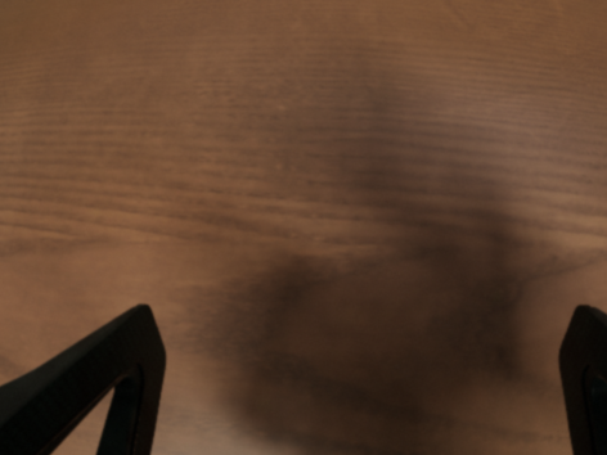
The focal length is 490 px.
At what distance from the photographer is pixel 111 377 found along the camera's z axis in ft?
0.265

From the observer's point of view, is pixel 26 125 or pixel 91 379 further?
pixel 26 125

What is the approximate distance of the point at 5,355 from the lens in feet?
0.631

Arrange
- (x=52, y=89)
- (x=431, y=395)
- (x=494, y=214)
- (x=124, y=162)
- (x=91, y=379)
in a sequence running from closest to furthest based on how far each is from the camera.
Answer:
1. (x=91, y=379)
2. (x=431, y=395)
3. (x=494, y=214)
4. (x=124, y=162)
5. (x=52, y=89)

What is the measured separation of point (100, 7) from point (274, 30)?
0.379 ft

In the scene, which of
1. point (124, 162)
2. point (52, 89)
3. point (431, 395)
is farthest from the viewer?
point (52, 89)

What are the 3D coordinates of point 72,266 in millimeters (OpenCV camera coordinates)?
(-105, 18, 204)

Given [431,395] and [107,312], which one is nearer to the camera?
[431,395]

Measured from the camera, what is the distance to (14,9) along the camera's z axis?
10.63 inches

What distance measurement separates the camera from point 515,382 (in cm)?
17.1

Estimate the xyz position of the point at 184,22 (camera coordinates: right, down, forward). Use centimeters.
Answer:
(-6.7, -11.2, 24.5)

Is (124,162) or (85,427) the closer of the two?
(85,427)

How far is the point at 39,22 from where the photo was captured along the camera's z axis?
0.261 m

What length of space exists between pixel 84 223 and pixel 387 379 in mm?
150

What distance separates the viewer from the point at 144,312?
0.096 metres

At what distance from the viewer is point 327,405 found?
176 mm

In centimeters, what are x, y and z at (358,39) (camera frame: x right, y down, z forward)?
(2.6, -9.5, 23.1)

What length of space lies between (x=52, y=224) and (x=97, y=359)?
0.161 m

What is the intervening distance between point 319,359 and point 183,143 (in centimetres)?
11.5

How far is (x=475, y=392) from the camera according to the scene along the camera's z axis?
0.171 meters

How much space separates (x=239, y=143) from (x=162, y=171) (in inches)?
1.48

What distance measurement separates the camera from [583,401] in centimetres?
8.1

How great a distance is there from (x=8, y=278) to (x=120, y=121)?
0.095 m
